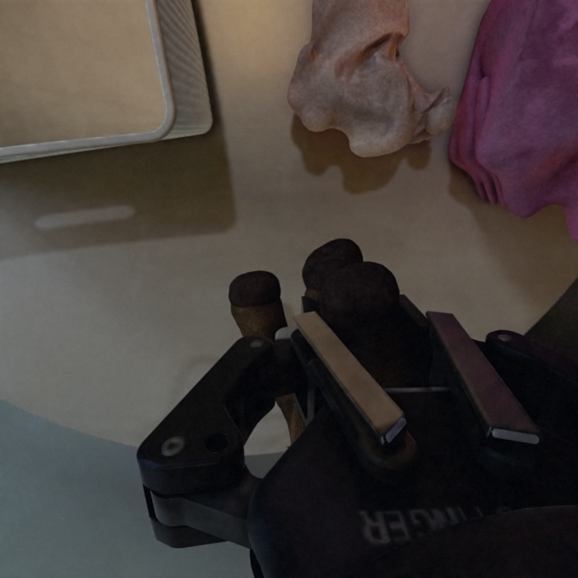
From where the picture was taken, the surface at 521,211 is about 29.0 cm away.
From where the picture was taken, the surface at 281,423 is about 44.5 cm away.
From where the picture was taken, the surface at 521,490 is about 6.6 cm away.
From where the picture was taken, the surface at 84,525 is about 54.1 cm away.
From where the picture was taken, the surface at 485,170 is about 30.4 cm away.
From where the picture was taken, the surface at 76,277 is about 36.5 cm away.
